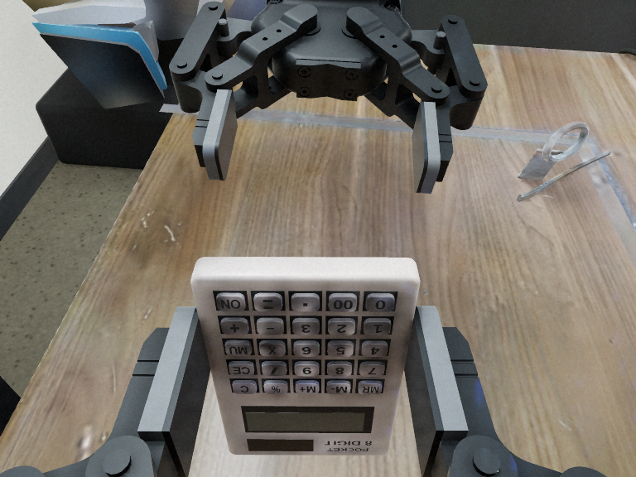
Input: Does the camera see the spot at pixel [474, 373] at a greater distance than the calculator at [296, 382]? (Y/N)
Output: N
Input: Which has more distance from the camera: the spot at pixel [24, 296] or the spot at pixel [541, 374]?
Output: the spot at pixel [24, 296]
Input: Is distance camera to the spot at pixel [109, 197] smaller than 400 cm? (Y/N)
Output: Y
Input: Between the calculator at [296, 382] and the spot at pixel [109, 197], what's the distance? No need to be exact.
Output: Close to 175 cm.
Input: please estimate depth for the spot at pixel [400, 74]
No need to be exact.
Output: Around 23 cm.
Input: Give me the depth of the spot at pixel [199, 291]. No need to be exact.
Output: Roughly 12 cm from the viewpoint.
